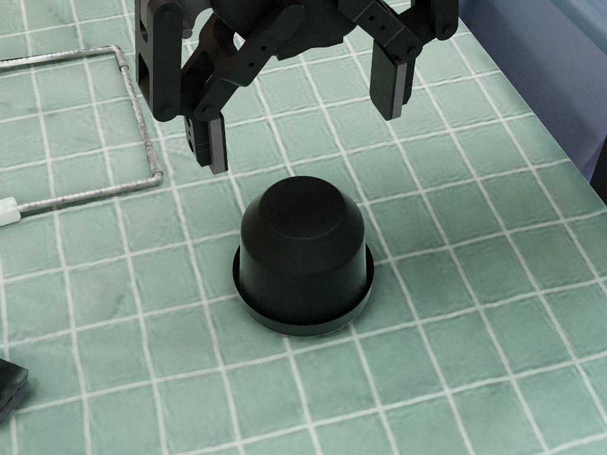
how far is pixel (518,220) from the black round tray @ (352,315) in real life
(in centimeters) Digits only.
13

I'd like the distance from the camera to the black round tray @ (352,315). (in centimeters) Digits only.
53

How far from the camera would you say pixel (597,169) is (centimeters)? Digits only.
67

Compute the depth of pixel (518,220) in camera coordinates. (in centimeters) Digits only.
58

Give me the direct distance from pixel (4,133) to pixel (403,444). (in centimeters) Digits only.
35

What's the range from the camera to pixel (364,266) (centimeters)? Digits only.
52

